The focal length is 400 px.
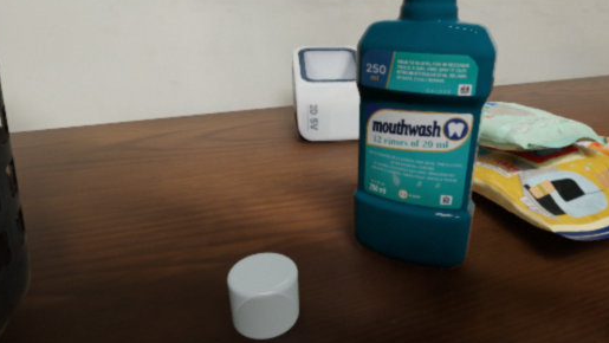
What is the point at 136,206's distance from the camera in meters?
0.324

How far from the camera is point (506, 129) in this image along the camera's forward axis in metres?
0.284

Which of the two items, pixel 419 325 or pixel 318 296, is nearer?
pixel 419 325

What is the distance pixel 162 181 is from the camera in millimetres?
365

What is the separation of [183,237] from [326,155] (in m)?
0.177

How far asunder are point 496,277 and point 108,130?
457 mm

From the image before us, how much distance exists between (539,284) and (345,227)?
12.5 cm

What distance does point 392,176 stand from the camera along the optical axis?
0.728ft

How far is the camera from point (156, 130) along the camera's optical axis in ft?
1.647

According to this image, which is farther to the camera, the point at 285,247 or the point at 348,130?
the point at 348,130

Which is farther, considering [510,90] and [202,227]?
[510,90]

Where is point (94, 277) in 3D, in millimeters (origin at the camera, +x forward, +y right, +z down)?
(246, -119, 60)

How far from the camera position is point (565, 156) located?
0.922 ft

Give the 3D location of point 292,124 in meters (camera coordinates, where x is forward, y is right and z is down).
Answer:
(0.512, -0.013, -0.060)

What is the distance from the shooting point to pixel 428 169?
0.210 metres

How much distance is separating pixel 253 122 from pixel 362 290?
0.344 meters

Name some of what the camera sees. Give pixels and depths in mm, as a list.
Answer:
- light teal wipes pack [520,130]: 275 mm
- teal mouthwash bottle [413,148]: 209 mm

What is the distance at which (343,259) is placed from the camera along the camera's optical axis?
24.8 cm
